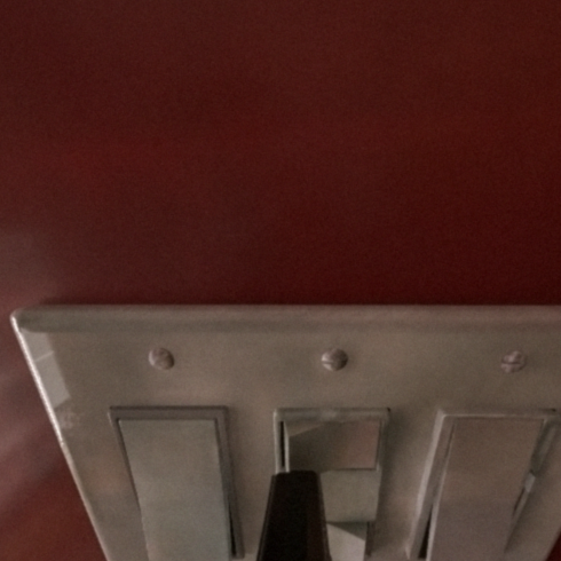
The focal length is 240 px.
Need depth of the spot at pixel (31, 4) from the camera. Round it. 6 centimetres.
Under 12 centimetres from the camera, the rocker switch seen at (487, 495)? Yes.
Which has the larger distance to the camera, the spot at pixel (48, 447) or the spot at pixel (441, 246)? The spot at pixel (48, 447).
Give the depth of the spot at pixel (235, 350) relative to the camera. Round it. 6 centimetres.
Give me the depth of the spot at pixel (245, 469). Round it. 7 centimetres.
